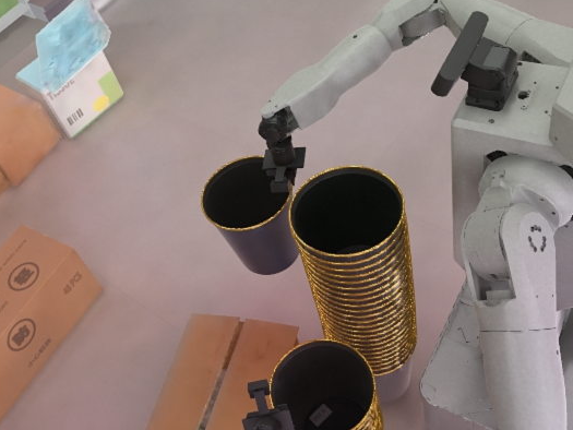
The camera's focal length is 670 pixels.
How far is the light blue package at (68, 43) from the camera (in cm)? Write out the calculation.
Actual size ~ 23.5 cm
Edges: (49, 22), (87, 63)
Size in pixels = sqrt((87 - 49)**2 + (63 - 22)**2) = 56 px
Distance from the camera = focal length * actual size / size in pixels = 670 * 23.5 / 56 = 281.2 cm
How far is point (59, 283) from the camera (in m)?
2.324
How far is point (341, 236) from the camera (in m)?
1.654
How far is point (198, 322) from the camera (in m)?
2.125
